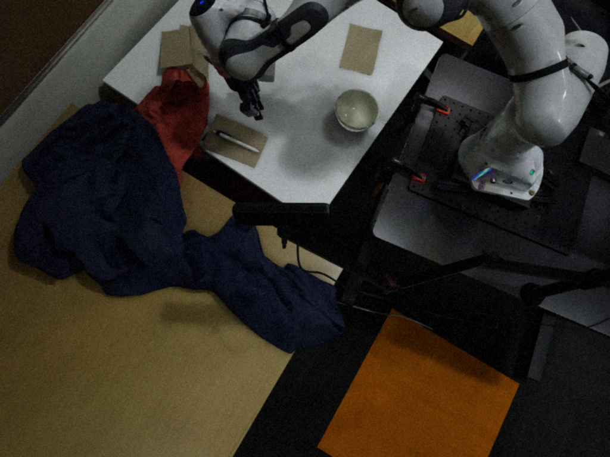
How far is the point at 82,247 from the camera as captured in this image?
3.972ft

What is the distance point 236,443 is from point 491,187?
2.944 feet

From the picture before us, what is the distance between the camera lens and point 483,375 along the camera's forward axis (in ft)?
6.62

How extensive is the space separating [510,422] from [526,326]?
402 mm

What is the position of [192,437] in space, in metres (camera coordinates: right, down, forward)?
(-0.275, 0.512, 1.193)

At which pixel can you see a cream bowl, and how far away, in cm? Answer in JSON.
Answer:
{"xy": [363, 109], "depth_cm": 147.0}

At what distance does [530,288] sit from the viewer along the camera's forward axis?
1.20 meters

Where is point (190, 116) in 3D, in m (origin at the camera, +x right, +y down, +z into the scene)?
(-0.322, -0.314, 1.367)

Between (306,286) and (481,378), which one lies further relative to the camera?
(481,378)

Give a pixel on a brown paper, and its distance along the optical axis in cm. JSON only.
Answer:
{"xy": [366, 46], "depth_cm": 153.8}

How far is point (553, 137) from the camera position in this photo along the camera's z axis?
34.77 inches

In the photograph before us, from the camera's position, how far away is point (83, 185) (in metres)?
1.26

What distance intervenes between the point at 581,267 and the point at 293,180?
799mm

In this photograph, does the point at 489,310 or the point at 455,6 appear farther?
the point at 489,310

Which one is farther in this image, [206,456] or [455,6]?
[206,456]

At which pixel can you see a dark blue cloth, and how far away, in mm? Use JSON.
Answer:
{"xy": [114, 179], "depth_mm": 1319}

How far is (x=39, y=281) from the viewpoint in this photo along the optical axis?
1260 mm

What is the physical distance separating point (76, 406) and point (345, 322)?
110.7 centimetres

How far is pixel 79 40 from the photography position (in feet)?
4.25

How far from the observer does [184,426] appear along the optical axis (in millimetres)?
1198
